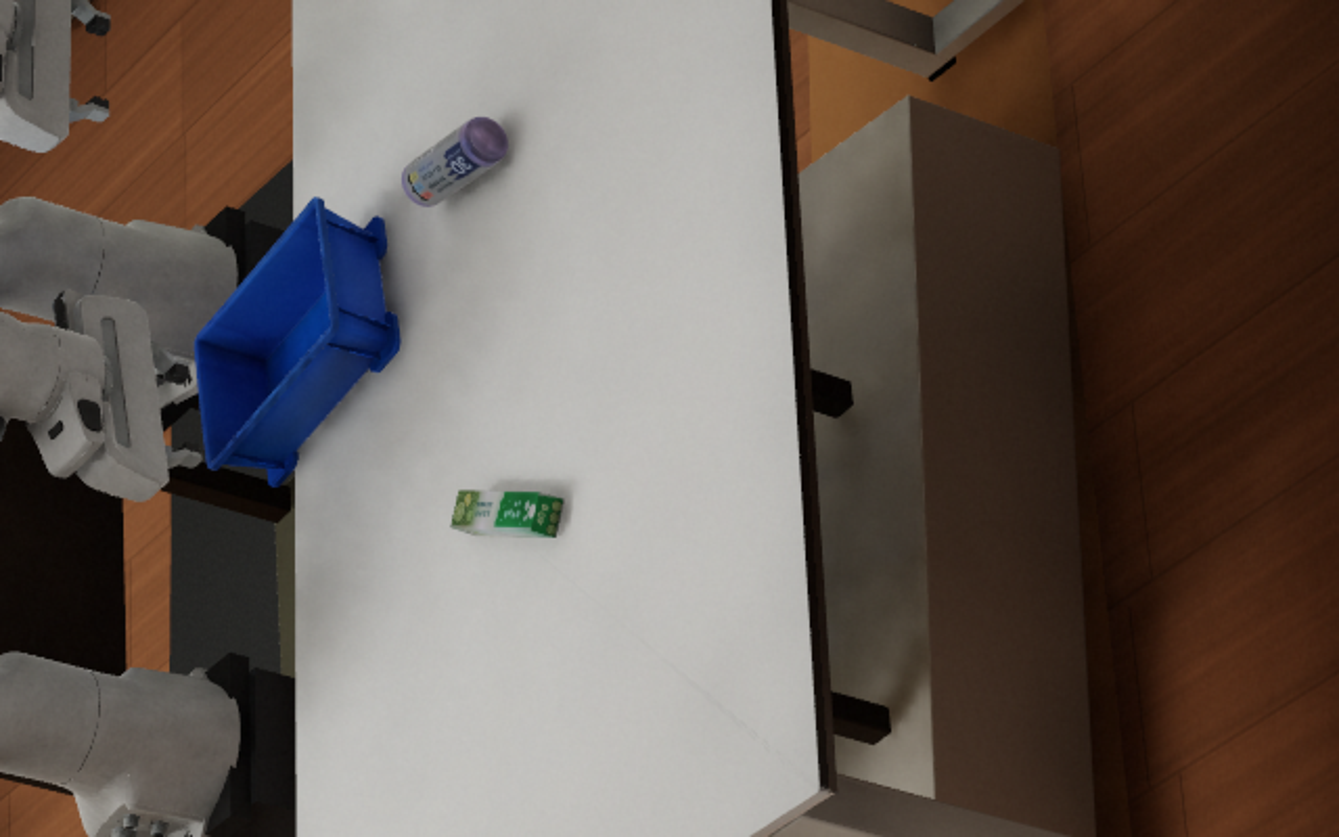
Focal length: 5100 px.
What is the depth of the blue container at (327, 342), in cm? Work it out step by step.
True span ≈ 26.9 cm
Opposite edges: (205, 452), (386, 237)
Apparent span = √((386 − 205)² + (452 − 237)²) = 281 px
Distance from the camera = focal length × true span ÷ apparent span = 5100 × 26.9 ÷ 281 = 488.2 cm
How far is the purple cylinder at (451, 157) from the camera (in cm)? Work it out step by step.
True span ≈ 4.6 cm
Opposite edges: (439, 140), (468, 181)
Apparent span = √((468 − 439)² + (181 − 140)²) = 50 px
Distance from the camera = focal length × true span ÷ apparent span = 5100 × 4.6 ÷ 50 = 469.2 cm
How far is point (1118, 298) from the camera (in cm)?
511.9
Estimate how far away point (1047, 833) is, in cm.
414.6
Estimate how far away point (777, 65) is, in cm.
427.7
